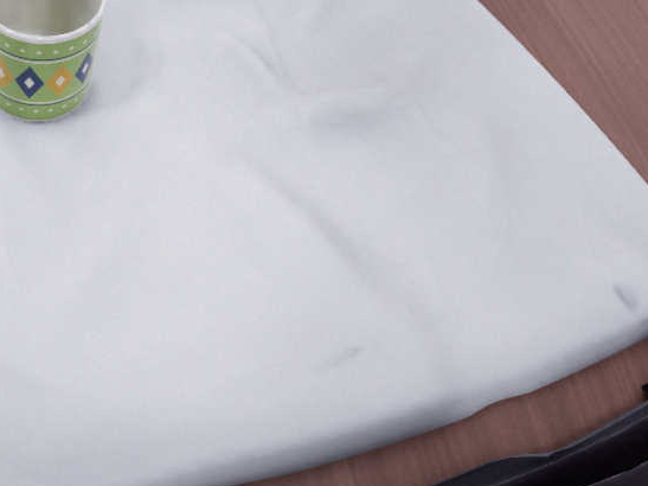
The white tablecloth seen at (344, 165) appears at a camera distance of 46 cm.
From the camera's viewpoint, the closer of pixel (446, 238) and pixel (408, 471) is pixel (408, 471).
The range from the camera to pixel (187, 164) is 41 cm.
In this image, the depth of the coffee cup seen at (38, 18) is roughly 39 cm.
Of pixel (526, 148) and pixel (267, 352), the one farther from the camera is pixel (526, 148).
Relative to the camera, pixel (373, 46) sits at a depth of 53 cm.
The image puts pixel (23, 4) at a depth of 37 cm.
